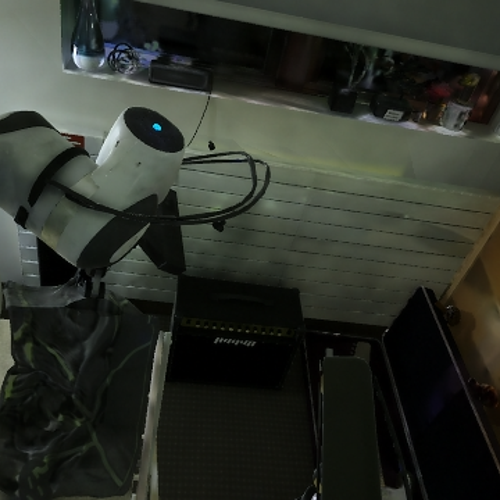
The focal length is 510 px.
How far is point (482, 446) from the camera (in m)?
1.601
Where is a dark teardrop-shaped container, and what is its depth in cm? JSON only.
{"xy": [84, 40], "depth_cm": 155.8}
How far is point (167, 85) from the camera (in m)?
1.644
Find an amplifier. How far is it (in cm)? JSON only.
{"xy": [209, 317], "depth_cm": 182.1}
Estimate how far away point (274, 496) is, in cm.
178.0
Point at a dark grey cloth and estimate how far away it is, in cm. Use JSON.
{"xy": [64, 447], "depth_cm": 69.8}
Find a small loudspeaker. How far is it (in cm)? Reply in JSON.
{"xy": [157, 74], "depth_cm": 161.8}
